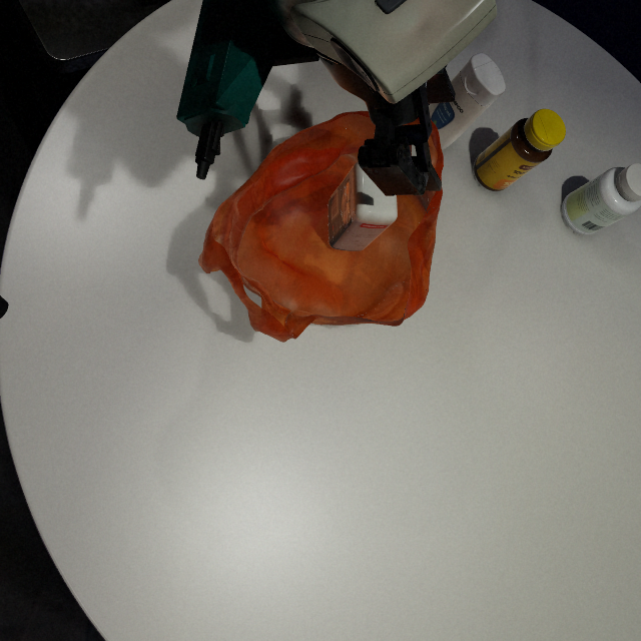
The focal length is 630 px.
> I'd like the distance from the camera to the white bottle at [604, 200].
Roughly 69.4 cm from the viewpoint.
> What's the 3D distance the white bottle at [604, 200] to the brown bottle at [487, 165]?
My estimate is 13.3 cm.
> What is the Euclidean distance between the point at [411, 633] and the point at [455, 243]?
Around 39.8 cm.
